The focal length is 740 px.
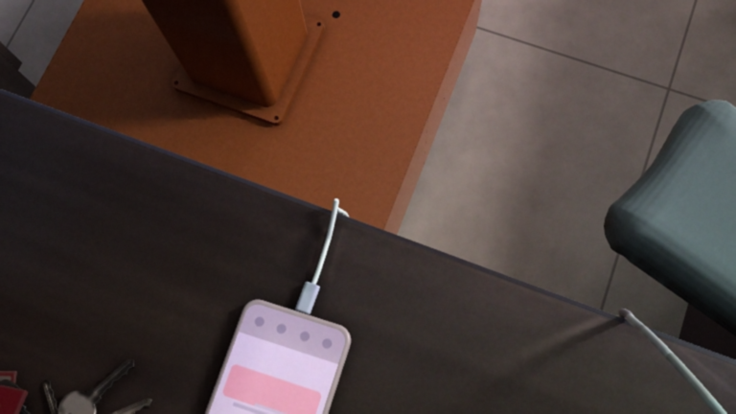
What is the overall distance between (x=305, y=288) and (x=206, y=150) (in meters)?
0.610

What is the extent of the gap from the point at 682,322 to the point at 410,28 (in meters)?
0.661

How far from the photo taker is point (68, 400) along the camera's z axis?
1.543 feet

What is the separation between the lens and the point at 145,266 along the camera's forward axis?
1.639ft

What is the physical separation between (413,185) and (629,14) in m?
0.566

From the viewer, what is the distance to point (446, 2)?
109.9 centimetres

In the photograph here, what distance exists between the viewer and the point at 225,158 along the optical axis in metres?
1.044

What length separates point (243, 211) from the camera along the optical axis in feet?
1.667

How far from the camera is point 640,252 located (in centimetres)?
63.9

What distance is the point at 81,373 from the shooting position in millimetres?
481

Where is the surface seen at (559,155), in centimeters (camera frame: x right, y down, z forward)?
(34.1, -9.1, 131.2)

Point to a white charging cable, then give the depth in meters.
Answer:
(310, 298), 0.481 meters

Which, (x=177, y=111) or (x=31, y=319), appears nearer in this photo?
(x=31, y=319)

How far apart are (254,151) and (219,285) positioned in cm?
56.9

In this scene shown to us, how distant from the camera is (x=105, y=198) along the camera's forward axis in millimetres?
515

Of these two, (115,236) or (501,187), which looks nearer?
(115,236)

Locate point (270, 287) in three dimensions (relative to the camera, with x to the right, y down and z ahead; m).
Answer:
(-0.065, 0.054, 0.492)

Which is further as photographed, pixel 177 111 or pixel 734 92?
pixel 734 92
